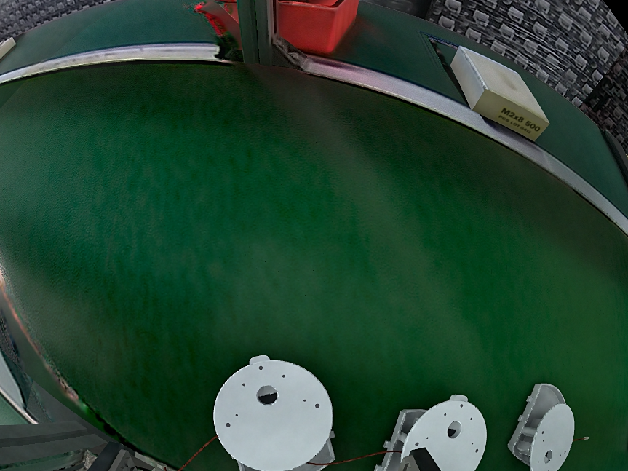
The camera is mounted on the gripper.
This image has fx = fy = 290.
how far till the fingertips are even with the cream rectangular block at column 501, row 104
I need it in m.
Something like 0.226 m.
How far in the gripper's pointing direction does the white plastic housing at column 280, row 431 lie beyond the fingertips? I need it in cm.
Around 5.2 cm forward.
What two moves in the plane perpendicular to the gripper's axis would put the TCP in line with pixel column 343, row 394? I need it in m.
The in-plane displacement from the gripper axis to pixel column 343, row 394 amounts to 0.046 m right and 0.044 m down.
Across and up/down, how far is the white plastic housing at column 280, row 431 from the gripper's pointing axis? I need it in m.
Move the gripper 0.005 m right and 0.040 m down.
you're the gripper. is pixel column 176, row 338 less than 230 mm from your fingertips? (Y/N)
Y
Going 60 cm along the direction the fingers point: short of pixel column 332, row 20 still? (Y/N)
N
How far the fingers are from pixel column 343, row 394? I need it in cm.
Approximately 10.8 cm.
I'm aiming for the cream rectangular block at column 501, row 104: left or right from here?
I'd say right.
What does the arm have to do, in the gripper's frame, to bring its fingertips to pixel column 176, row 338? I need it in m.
Measured from the fingertips in the gripper frame, pixel column 176, row 338 lies 0.066 m left, 0.012 m down and 0.106 m forward.
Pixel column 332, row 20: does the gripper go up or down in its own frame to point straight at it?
In gripper coordinates, the vertical direction toward pixel column 332, row 20 is up.
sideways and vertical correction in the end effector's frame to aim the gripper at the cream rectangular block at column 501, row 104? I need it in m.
The sideways and vertical offset from the gripper's axis to the cream rectangular block at column 501, row 104 is 0.289 m right and 0.222 m up.
